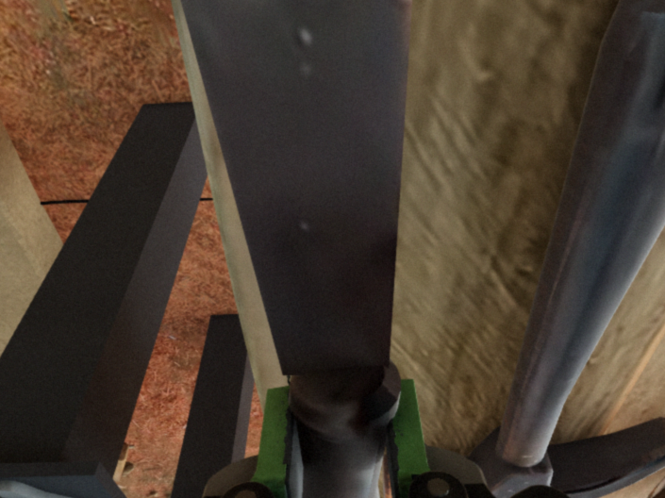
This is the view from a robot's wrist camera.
[request] Now determine: pixel (397,9) or pixel (488,158), which is farther from the camera?
[reply] pixel (488,158)
[request] What depth would a depth sensor at the camera report for pixel (541,398) (centimetres)? Round it.
[reply] 22 cm
[request] Please compute the straight-line distance between pixel (541,398) and pixel (206,399). Use centimetres. Round it.
[reply] 113 cm
[request] What's the distance from my viewpoint to pixel (468,461) (centimetres)? Round it.
[reply] 12 cm
[request] How far apart are pixel (212,496) and pixel (397,9) in real space, point to point (centimetres)? Round it.
[reply] 10 cm
[request] What depth would a depth sensor at the camera report for pixel (212,496) (centimetres)? Round it.
[reply] 12 cm
[request] Let me know the depth of pixel (206,399). Use centimetres. Round it.
[reply] 124 cm
